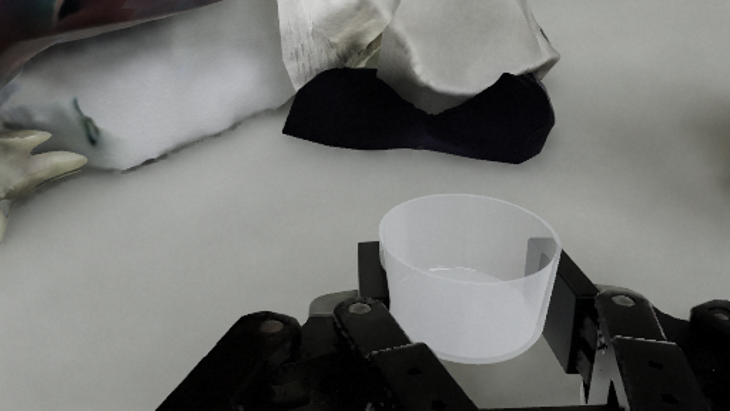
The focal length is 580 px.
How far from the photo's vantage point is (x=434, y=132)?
31.2 cm

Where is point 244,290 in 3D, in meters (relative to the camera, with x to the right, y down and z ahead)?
(-0.053, 0.038, 0.256)

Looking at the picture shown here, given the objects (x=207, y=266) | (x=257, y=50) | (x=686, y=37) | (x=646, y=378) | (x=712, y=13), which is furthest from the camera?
(x=712, y=13)

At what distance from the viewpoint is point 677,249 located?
25.0 cm

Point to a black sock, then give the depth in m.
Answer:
(525, 126), 0.284 m

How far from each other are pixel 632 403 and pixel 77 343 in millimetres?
224

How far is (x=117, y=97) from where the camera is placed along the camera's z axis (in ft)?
1.033

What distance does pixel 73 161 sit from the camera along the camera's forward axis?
0.325 metres

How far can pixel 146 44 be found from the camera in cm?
31.0

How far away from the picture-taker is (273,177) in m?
0.319

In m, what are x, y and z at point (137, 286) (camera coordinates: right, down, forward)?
(-0.104, 0.037, 0.264)

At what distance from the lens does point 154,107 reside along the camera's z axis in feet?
1.067

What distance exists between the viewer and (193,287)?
0.853 ft

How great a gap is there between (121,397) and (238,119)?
19.3cm

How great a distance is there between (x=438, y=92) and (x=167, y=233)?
6.10 inches

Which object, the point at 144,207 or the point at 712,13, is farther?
the point at 712,13

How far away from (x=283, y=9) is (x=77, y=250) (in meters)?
0.161

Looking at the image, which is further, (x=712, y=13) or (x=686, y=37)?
(x=712, y=13)
